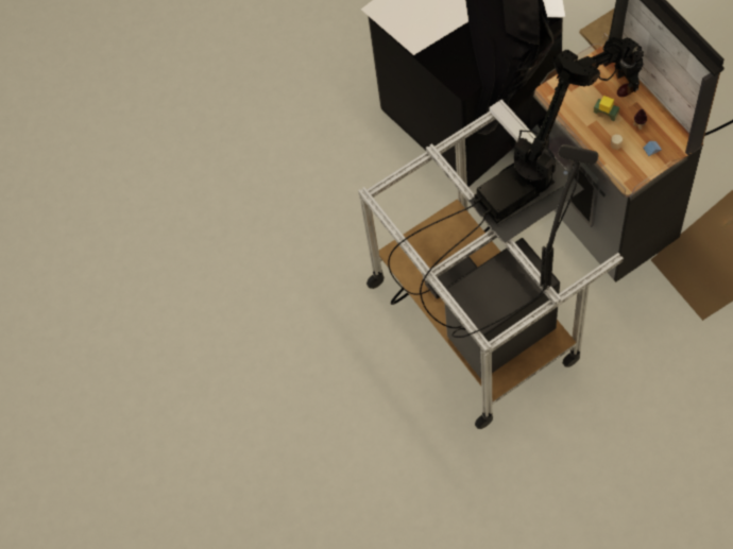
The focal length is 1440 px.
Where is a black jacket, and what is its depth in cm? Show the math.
Location: (525, 43)
Edges: (469, 28), (549, 20)
Size in the image = √((549 − 469)² + (28 − 20)²) = 80 px
True size ≈ 21.7 cm
Depth = focal length × true size ÷ size in the image = 1440 × 21.7 ÷ 80 = 390.6 cm
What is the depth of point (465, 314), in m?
3.48
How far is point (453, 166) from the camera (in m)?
4.23
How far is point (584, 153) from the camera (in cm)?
326.7
